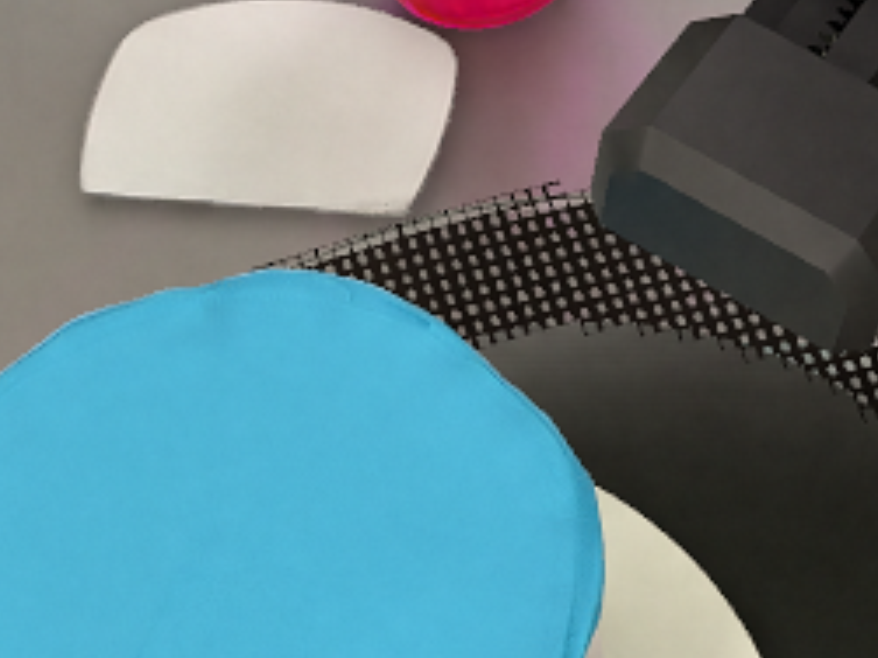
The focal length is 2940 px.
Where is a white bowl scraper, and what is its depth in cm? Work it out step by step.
Location: (201, 117)
Edges: (94, 91), (450, 114)
Apparent span = √((450 − 94)² + (114 − 91)²) = 357 px
Real span ≈ 11.1 cm
Depth = focal length × real span / apparent span = 2940 × 11.1 / 357 = 91.4 cm
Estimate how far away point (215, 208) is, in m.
0.870
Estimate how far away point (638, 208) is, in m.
0.544
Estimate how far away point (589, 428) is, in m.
0.693
